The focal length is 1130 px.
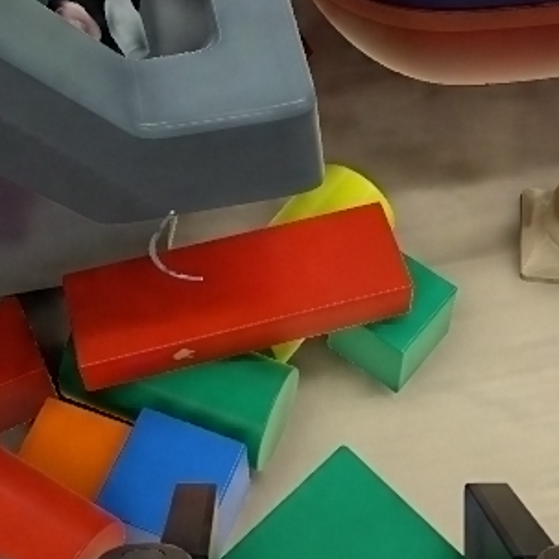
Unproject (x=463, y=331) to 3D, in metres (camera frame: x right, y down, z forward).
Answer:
(0.055, 0.015, 0.338)

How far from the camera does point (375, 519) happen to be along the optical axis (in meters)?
0.170

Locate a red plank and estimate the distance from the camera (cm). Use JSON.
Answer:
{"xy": [133, 327], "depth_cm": 29.0}

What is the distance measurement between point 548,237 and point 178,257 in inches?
4.60

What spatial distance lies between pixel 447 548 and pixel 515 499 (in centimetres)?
1.3

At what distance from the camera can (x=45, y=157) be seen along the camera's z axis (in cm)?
22.2

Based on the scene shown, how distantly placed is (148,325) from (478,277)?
0.366 ft

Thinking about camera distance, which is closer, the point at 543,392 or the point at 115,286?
the point at 115,286

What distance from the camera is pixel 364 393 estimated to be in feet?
1.077

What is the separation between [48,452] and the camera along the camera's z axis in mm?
292

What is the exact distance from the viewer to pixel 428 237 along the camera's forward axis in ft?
1.168

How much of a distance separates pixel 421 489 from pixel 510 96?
146mm

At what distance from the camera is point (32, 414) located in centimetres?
32.2

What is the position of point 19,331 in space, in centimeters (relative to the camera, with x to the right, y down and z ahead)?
(-7.1, 1.4, 31.1)

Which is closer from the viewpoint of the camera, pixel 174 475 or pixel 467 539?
pixel 467 539

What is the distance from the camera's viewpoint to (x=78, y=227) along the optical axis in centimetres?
31.2

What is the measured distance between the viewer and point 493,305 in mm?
343

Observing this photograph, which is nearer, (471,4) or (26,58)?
(26,58)
